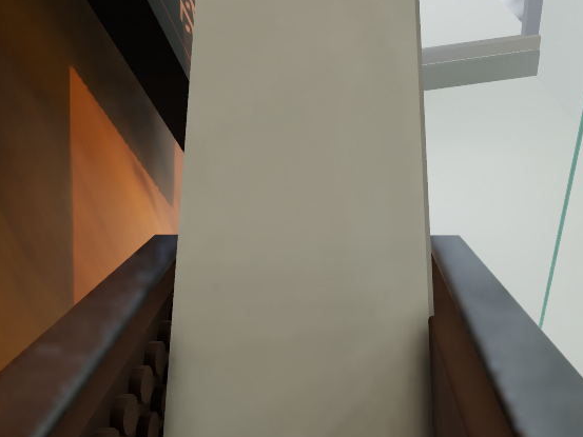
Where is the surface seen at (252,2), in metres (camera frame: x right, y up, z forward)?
(-0.004, 0.024, 0.063)

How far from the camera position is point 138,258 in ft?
0.211

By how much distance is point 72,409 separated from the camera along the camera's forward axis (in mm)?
40

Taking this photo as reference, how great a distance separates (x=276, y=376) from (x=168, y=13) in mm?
192

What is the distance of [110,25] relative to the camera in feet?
0.657

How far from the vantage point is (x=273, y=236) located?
55mm

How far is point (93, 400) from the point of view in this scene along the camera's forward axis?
4.1 cm

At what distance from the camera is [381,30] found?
0.198 feet

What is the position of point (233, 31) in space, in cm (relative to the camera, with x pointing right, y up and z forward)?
(-0.6, 2.1, 6.2)

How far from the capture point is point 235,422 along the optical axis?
0.163ft

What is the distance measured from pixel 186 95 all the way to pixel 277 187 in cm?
18.8

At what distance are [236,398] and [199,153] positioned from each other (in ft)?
0.082

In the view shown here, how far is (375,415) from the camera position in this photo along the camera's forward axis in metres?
0.049

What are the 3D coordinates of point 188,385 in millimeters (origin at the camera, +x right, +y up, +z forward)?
(-10, -16, 51)

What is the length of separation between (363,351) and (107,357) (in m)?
0.022

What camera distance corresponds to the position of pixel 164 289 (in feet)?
0.192

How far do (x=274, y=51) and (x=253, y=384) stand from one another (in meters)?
0.035
